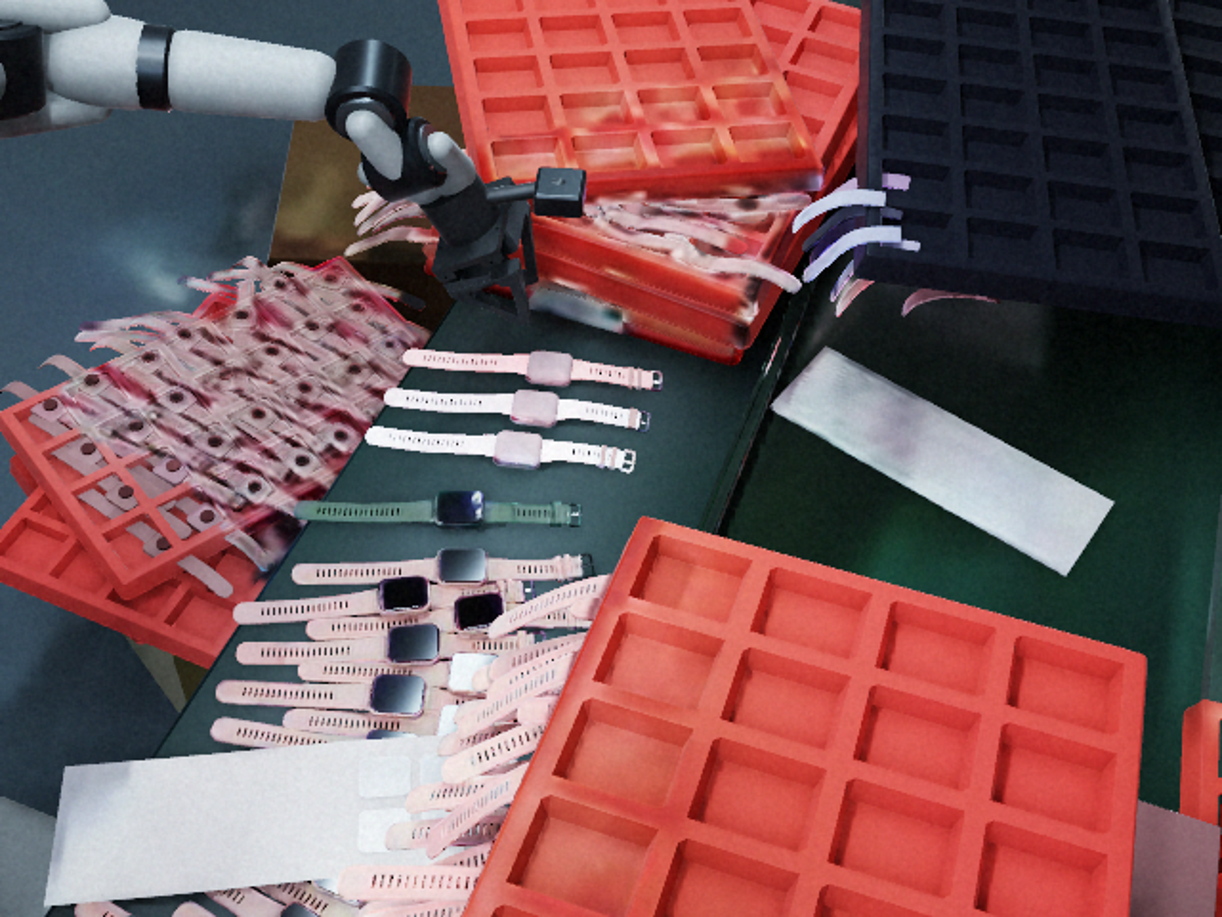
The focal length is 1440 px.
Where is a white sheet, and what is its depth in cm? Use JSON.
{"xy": [934, 442], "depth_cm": 136.0}
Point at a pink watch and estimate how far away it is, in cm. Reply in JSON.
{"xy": [493, 606], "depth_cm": 118.8}
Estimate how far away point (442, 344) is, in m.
1.402
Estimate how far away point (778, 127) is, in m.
1.419
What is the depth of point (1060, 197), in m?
1.359
